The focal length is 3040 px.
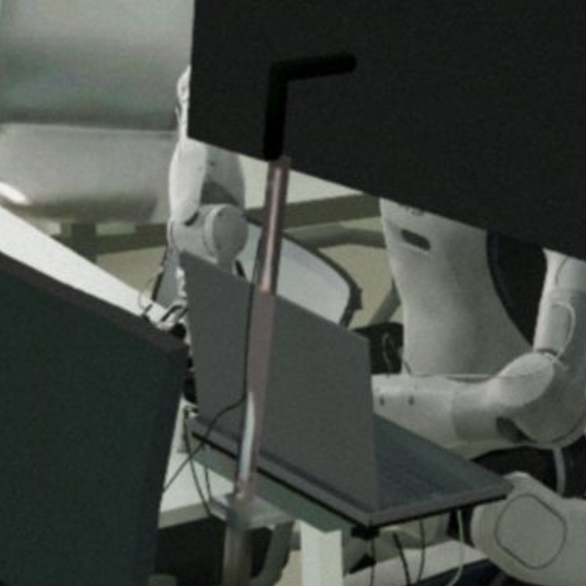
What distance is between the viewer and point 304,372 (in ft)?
12.437

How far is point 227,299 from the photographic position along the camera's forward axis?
3870 millimetres

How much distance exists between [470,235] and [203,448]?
0.517 m

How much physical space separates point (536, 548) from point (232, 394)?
792mm

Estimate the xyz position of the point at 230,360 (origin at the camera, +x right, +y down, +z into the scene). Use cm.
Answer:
(-8.0, 8.7, 391.7)

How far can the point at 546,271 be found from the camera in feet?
14.457

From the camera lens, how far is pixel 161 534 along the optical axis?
471.9 centimetres

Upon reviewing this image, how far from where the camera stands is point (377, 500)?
3.769 metres

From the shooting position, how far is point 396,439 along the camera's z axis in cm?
403.3

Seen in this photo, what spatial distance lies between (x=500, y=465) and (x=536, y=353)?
1.417ft

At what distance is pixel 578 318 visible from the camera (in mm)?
4159

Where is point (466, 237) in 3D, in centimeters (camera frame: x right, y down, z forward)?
(24.8, -8.0, 435.0)

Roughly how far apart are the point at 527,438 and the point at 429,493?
13.54 inches

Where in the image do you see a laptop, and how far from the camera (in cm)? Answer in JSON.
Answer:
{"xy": [362, 477], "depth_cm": 377.6}

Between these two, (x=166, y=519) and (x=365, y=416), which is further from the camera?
(x=166, y=519)

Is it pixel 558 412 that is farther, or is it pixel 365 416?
pixel 558 412

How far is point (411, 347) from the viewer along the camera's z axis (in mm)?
4519

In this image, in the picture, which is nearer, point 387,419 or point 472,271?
point 387,419
